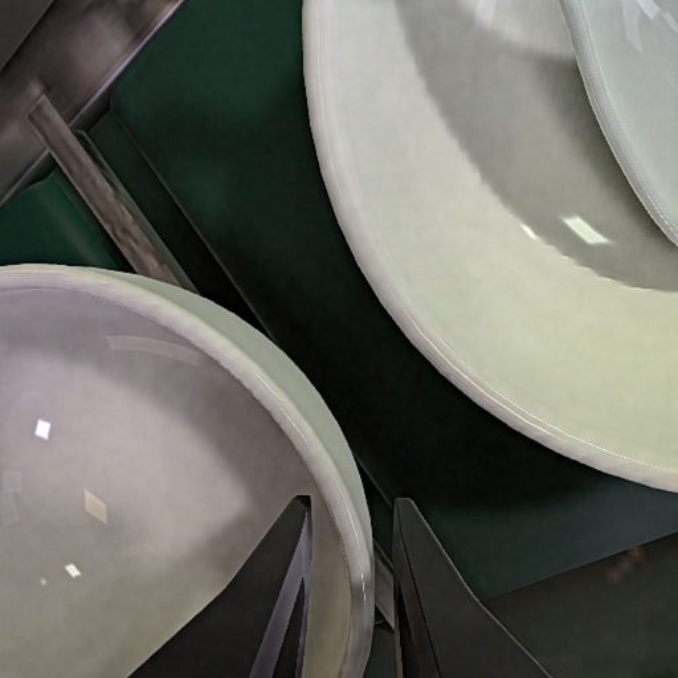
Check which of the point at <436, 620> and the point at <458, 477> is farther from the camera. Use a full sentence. Of the point at <436, 620> and the point at <458, 477>, the one sitting further away is the point at <458, 477>.
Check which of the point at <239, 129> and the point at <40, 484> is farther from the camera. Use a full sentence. Of the point at <239, 129> and the point at <40, 484>, the one sitting further away is the point at <40, 484>.
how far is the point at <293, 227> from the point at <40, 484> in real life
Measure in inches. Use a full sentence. A straight line from the point at <40, 484> to the point at <293, 227> would be 4.0 in long.
